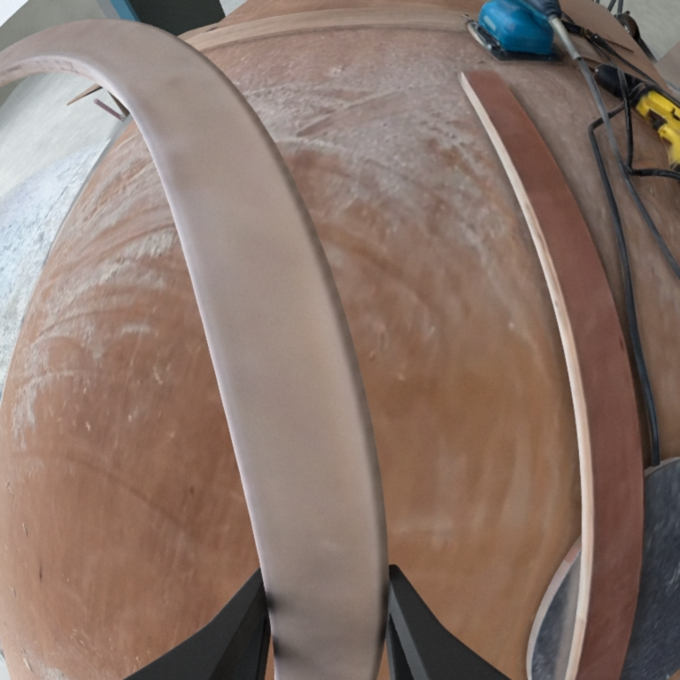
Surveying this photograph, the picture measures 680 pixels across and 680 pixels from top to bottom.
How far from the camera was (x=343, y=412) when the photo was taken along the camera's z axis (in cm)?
7.7

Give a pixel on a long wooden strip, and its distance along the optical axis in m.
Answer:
(298, 17), 0.395 m

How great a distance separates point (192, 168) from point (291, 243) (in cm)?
3.9

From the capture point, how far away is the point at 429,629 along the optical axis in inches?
2.01

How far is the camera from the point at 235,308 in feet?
0.260

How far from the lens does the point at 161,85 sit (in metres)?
0.086

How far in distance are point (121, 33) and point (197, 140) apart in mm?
106

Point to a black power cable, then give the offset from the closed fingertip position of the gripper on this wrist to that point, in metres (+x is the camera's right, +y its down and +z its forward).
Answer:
(646,394), offset (0.236, -0.032, 0.096)

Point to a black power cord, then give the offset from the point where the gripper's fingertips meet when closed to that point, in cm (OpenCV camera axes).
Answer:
[627, 110], offset (32.5, -33.0, 13.5)

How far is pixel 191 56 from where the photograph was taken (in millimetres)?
88

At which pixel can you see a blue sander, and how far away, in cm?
(531, 23), 25.5 cm

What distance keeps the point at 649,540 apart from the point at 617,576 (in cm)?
4.9

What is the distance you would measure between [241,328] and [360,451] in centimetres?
4.0

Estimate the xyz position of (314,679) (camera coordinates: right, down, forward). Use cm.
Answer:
(-0.8, 10.5, 6.8)

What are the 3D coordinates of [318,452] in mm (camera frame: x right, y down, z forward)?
(-5, 26, 76)

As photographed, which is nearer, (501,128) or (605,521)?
(605,521)

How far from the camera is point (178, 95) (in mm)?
86

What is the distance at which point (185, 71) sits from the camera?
0.087 m

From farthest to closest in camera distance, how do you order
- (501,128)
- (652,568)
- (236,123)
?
(501,128) → (652,568) → (236,123)

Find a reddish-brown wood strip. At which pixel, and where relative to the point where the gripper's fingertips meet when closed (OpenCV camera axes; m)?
(622, 509), offset (0.188, 0.038, 0.063)

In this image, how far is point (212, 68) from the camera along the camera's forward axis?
0.286 feet
